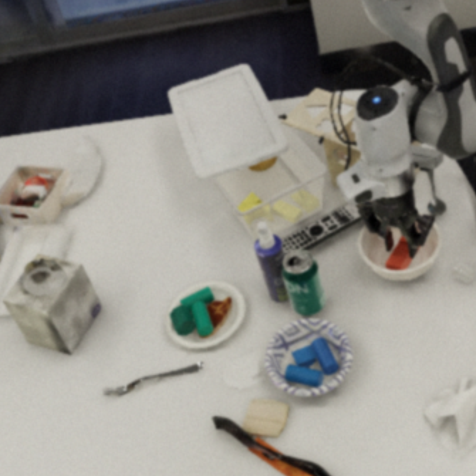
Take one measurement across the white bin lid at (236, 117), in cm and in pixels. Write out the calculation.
Real size ≈ 20.4 cm
Edge pixels: (180, 137), (271, 106)
Apparent size = √((271 − 180)² + (137 − 106)²) = 96 px
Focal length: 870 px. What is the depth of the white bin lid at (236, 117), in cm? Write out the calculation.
Depth = focal length × real size / apparent size = 870 × 20.4 / 96 = 184.9 cm
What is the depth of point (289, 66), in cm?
347.4
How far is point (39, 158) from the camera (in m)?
2.110
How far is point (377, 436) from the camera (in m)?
1.379
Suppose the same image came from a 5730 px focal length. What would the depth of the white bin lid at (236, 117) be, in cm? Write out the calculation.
Depth = focal length × real size / apparent size = 5730 × 20.4 / 96 = 1217.6 cm
